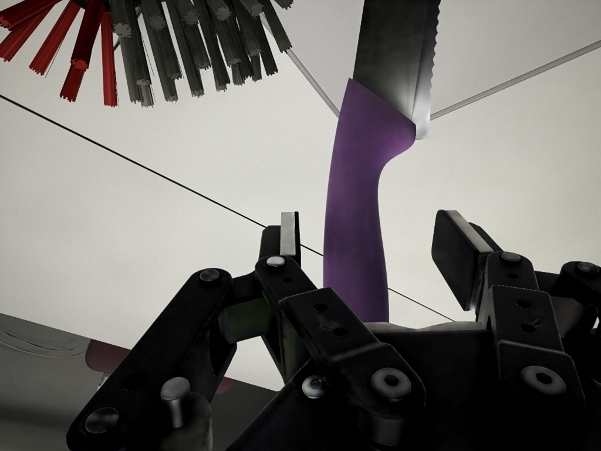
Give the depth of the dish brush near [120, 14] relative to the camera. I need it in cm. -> 10.1
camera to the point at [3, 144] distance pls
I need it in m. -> 0.469
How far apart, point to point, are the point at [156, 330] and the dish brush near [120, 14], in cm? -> 7.5
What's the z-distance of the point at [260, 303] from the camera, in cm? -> 11.6
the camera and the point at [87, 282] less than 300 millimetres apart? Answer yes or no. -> No
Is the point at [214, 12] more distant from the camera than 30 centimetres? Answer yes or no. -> No
